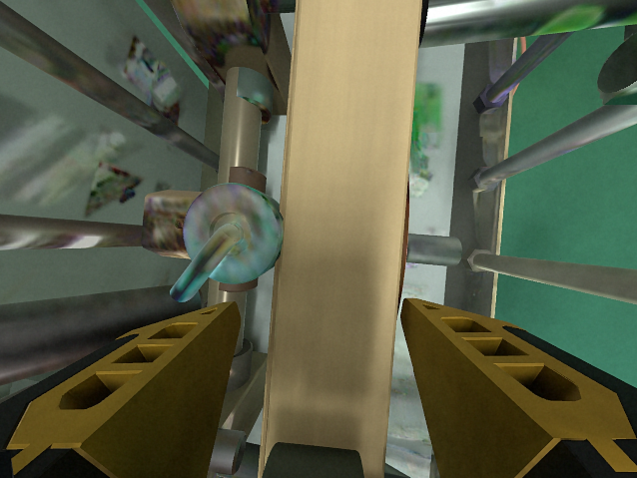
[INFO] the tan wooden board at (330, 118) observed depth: 93 mm
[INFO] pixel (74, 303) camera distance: 72 mm
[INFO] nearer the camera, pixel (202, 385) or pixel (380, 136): Pixel (202, 385)
